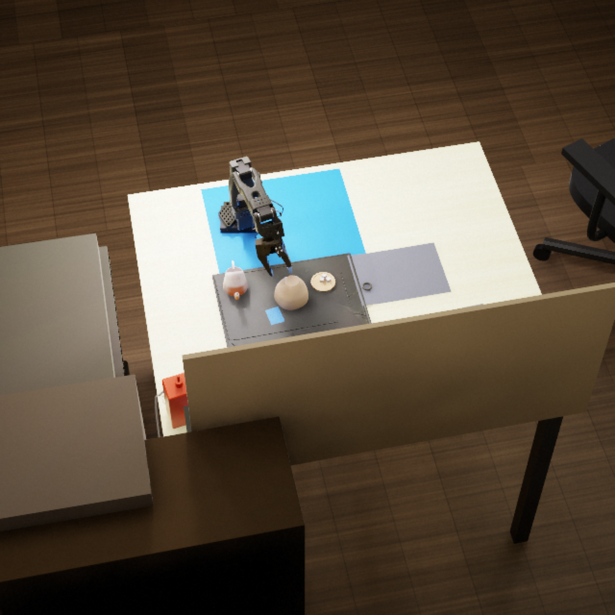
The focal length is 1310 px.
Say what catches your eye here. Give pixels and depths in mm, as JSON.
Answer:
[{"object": "grey sheet", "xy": [390, 274], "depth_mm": 3313}, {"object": "beige rounded container", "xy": [289, 292], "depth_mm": 3202}]

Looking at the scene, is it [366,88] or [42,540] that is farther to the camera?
[366,88]

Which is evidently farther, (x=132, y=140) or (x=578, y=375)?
(x=132, y=140)

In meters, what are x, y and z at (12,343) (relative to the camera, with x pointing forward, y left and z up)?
(3.029, 0.682, -0.083)

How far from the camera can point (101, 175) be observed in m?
4.536

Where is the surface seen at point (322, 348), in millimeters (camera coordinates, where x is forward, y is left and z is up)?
(2662, -30, -83)

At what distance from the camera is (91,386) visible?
2.795 m

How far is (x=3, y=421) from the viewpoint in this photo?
2.741 m

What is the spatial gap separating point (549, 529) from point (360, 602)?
58.2cm

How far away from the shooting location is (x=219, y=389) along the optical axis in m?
2.701

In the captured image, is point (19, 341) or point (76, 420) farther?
point (19, 341)

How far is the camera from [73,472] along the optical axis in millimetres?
2666

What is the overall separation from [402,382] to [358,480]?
1.026 m

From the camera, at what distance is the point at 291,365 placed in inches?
105.80

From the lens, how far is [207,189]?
349.1cm

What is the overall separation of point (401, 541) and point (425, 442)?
0.337m

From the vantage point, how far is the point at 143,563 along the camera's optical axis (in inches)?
103.62

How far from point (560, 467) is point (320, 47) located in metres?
1.962
